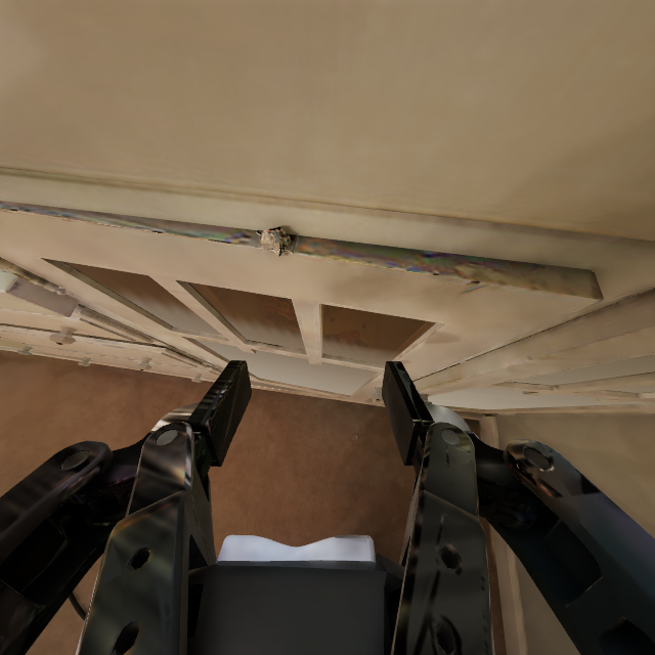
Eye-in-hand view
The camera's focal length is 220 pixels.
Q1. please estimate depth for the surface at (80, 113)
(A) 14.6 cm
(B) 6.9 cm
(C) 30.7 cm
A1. B

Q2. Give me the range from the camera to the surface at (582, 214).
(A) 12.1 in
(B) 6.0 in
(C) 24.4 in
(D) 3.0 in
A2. D

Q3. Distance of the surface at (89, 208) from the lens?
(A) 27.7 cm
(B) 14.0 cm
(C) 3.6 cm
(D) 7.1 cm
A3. B

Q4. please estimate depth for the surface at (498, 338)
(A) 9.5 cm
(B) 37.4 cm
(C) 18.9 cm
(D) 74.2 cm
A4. C

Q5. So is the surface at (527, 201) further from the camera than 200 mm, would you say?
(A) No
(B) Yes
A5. A

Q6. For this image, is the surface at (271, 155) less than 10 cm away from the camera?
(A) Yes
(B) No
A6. A

